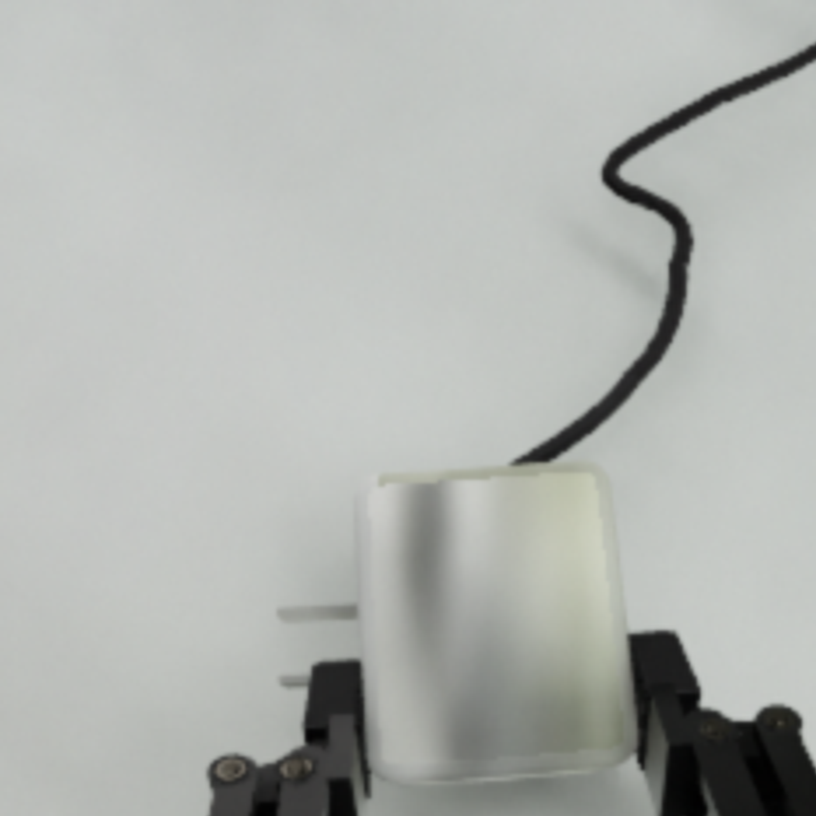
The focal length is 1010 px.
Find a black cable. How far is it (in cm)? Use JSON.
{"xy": [681, 222], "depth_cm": 23.1}
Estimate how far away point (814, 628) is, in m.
0.222
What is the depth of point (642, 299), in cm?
25.7
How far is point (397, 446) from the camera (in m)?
0.239
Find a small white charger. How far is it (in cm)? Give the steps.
Position in the image: (499, 583)
Edge pixels: (440, 469), (466, 780)
Size in pixels = √((466 - 440)² + (780 - 469)²) = 312 px
True size ≈ 5.4 cm
Distance from the camera = focal length × true size / size in pixels = 1010 × 5.4 / 312 = 17.5 cm
